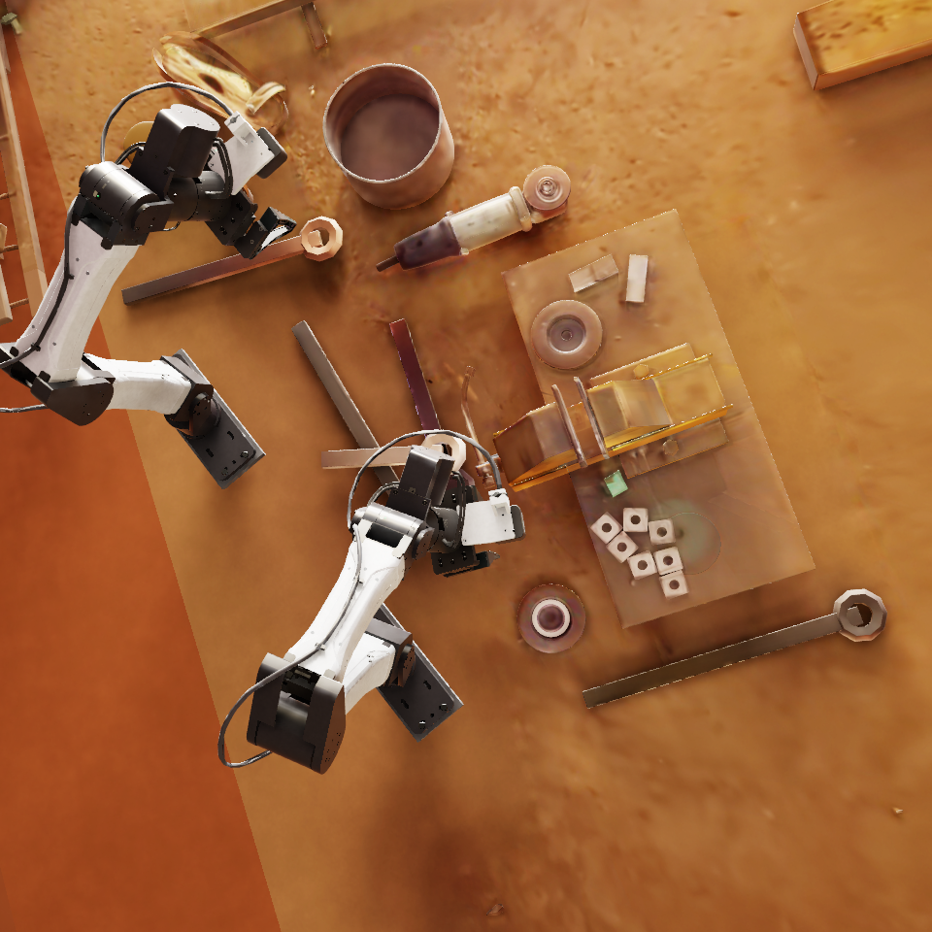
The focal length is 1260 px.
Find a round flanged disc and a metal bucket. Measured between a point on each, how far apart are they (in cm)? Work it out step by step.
Round flanged disc: at (547, 623), depth ≈ 182.5 cm
Metal bucket: at (400, 143), depth ≈ 195.1 cm
Offset across the image ≈ 75.8 cm
Depth offset = 195.1 − 182.5 = 12.6 cm
Distance = √(offset across the image² + depth offset²) = √(75.8² + 12.6²) = 76.8 cm
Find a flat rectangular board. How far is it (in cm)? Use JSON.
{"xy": [711, 500], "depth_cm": 169.8}
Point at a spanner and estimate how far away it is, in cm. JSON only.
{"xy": [307, 243], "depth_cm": 197.8}
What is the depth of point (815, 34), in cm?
183.4
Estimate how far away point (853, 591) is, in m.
1.74
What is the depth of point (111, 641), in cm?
196.0
